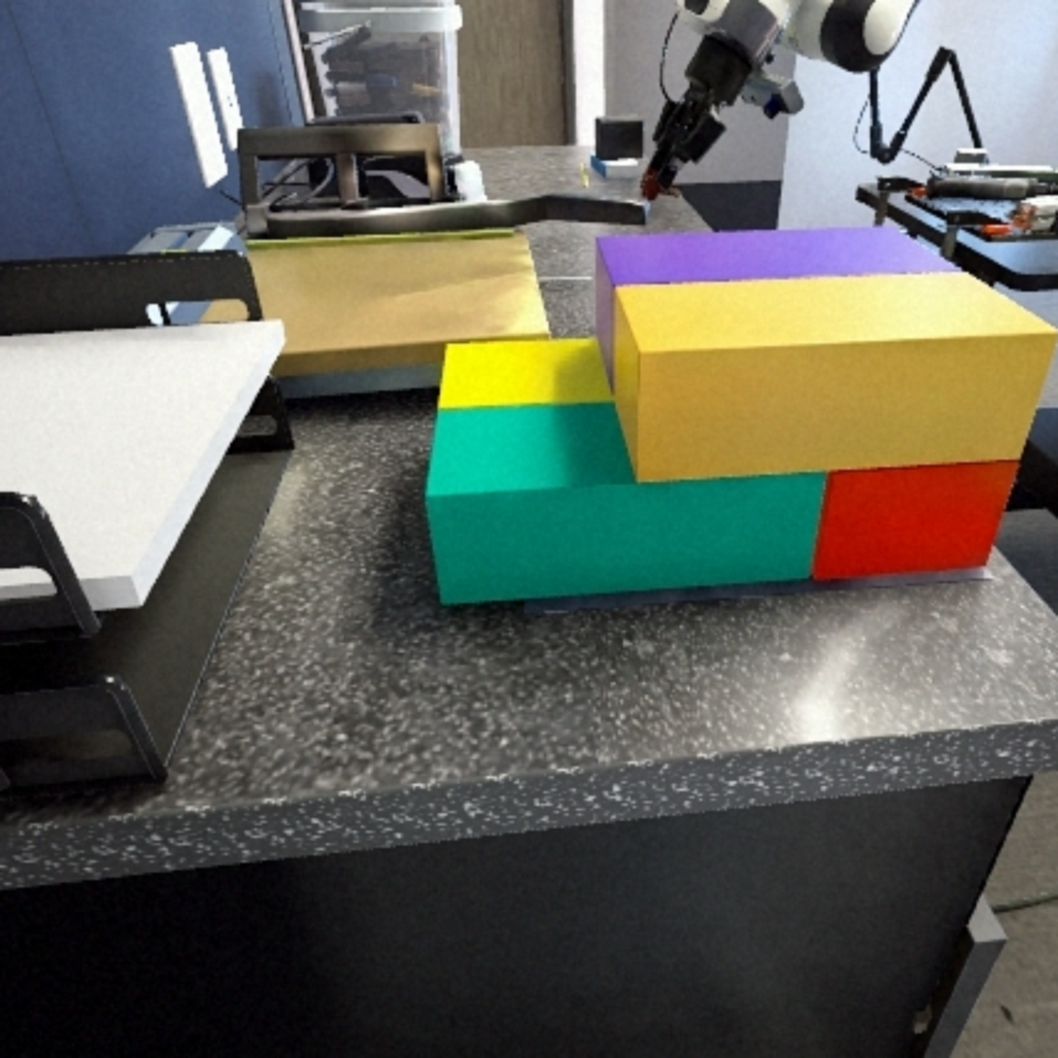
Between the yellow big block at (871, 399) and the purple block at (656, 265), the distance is 15 centimetres.
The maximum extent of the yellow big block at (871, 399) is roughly 20 centimetres.
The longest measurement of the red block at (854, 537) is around 10 centimetres.
